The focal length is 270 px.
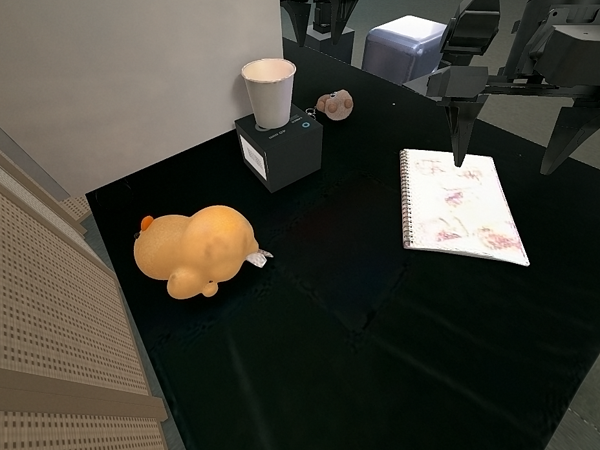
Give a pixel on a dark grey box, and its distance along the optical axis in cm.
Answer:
[276,153], 39.1 cm

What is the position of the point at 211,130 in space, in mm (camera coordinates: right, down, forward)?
(-147, -155, 429)

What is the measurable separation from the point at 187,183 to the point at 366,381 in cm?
40.2

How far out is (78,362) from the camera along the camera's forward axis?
612 mm

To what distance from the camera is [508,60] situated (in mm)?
274

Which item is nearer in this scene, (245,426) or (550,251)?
(245,426)

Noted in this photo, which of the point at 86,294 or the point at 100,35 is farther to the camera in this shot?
the point at 86,294

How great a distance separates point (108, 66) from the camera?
0.297 meters

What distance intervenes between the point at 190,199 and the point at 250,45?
0.254 metres

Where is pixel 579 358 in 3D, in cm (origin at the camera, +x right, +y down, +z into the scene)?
(29.2, 13.9, 29.2)

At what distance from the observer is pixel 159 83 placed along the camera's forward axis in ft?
1.115

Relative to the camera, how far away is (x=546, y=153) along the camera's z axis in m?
0.309

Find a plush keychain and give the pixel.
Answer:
(336, 105)

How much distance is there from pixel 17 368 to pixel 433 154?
2.718ft

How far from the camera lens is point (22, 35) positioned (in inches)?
9.56

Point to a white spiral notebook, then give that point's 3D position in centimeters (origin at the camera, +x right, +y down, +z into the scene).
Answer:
[469, 221], at (24.3, -0.6, 39.1)

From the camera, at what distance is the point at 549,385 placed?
0.911 feet

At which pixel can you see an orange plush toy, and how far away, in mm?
(203,257), 298 mm

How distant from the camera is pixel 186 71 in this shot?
35.1cm

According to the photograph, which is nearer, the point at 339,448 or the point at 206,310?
the point at 339,448

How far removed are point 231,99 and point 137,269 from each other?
0.293m

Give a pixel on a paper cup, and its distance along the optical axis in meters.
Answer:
(266,86), 0.347 meters
